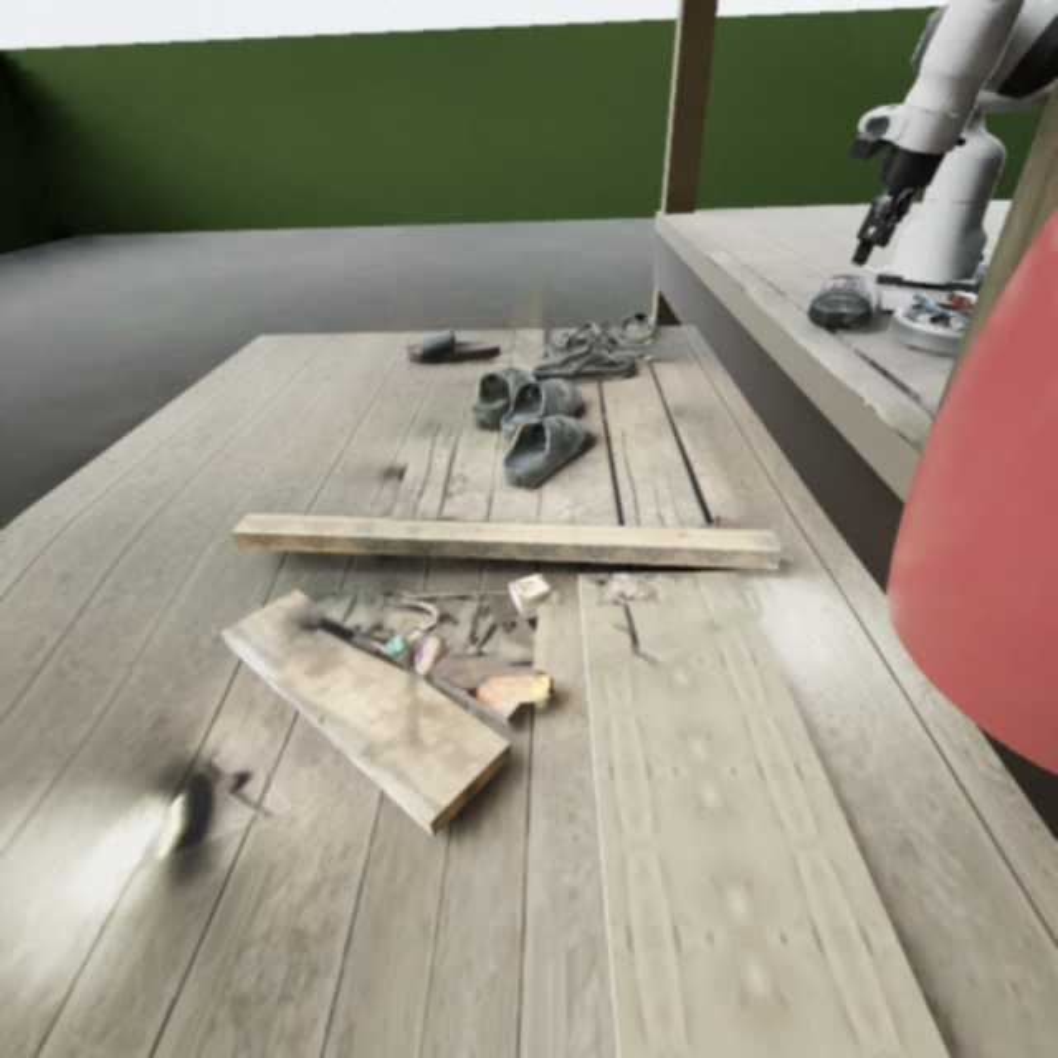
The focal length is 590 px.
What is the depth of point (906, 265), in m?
1.20
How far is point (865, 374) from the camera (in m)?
0.82
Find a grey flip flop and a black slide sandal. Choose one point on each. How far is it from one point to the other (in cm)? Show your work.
Grey flip flop: at (594, 366), depth ≈ 140.9 cm
Black slide sandal: at (834, 306), depth ≈ 102.3 cm
Gap across the image ≈ 37.2 cm
Depth gap = 140.9 - 102.3 = 38.6 cm
Total distance = √(gap across the image² + depth gap²) = √(37.2² + 38.6²) = 53.6 cm
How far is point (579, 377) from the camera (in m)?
1.38
